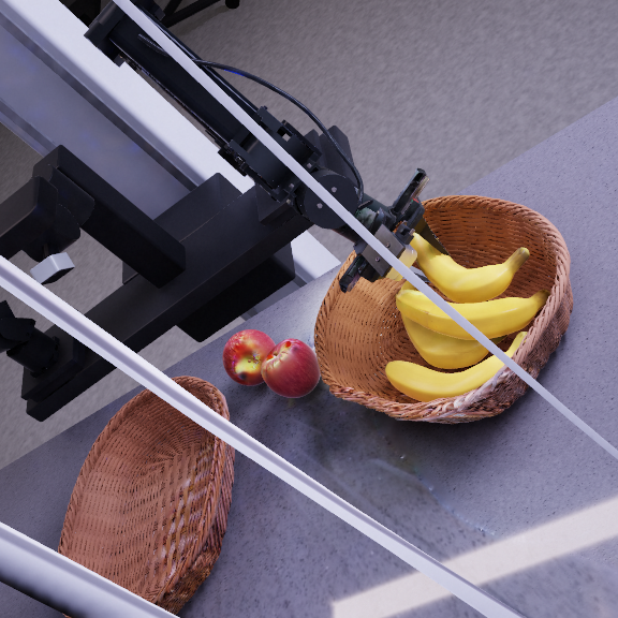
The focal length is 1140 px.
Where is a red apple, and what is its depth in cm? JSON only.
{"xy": [299, 366], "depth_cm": 146.7}
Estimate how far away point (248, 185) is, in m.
2.021
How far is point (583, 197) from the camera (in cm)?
138.7
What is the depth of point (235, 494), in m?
1.487
